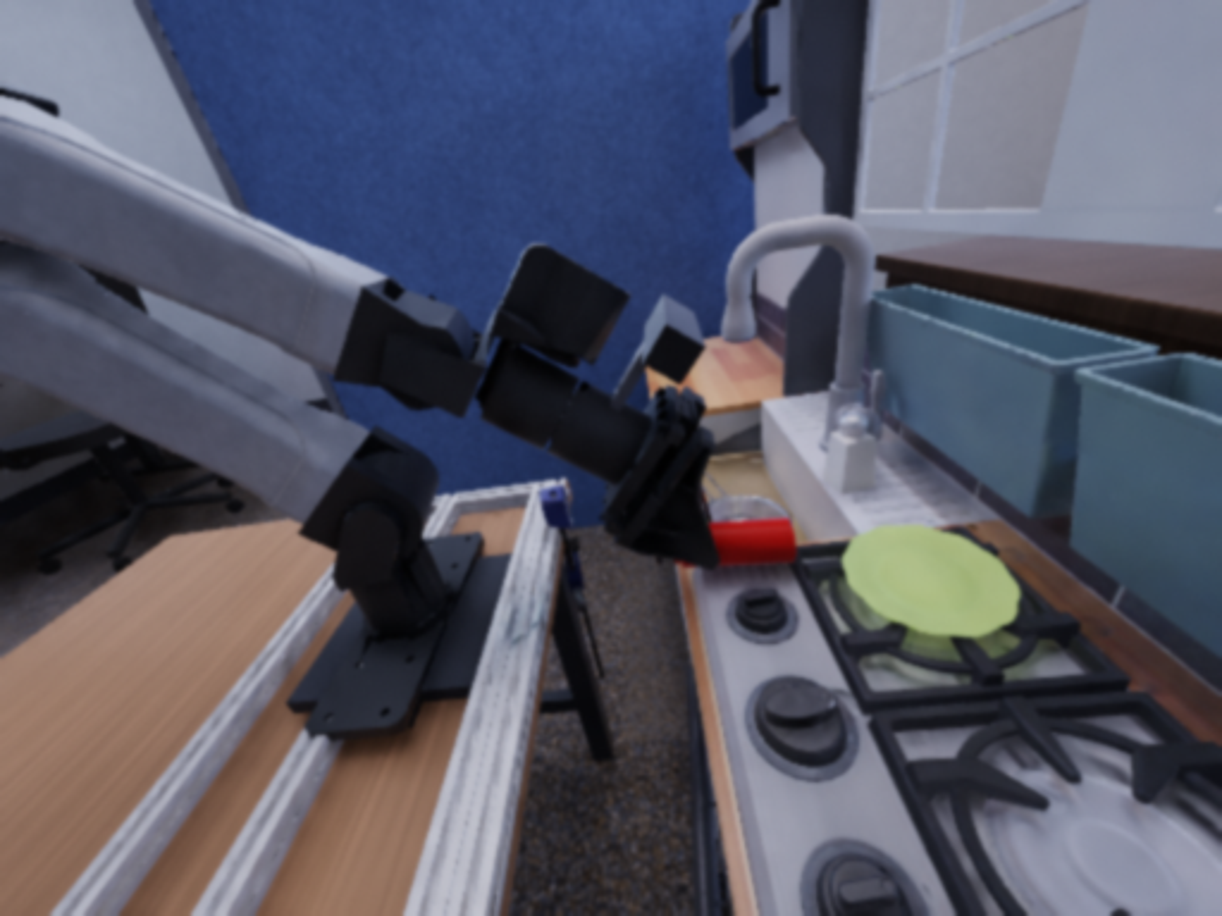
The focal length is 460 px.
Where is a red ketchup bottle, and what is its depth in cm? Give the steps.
Location: (741, 535)
Edge pixels: (716, 544), (794, 539)
Size in pixels = √((794 − 716)² + (544 − 539)²) = 78 px
True size ≈ 5.7 cm
Distance = focal length × true size / size in pixels = 460 × 5.7 / 78 = 33.6 cm
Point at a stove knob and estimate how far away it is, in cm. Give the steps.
Location: (805, 733)
Edge pixels: (754, 722), (844, 722)
Size in pixels = 844 − 754 = 90 px
True size ≈ 4.7 cm
Distance = focal length × true size / size in pixels = 460 × 4.7 / 90 = 24.0 cm
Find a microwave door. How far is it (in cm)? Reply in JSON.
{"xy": [772, 51], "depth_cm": 55.3}
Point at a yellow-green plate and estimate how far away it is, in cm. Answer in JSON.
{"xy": [917, 595], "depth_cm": 29.8}
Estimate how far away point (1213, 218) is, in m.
0.222
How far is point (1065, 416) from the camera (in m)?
0.277
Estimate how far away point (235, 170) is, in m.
0.920
